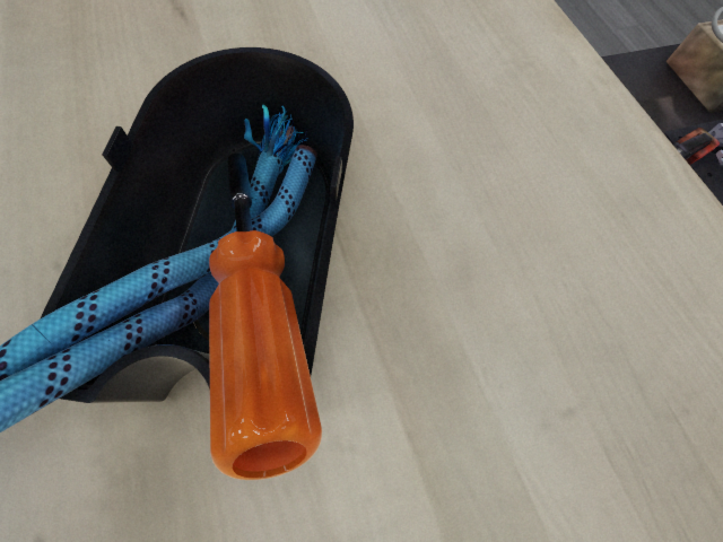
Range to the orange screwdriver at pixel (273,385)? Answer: 107mm
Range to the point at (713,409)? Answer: 197mm
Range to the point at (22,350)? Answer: 121mm
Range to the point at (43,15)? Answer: 287mm
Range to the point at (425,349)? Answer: 201mm
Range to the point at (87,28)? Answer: 284mm
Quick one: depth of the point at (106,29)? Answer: 285mm
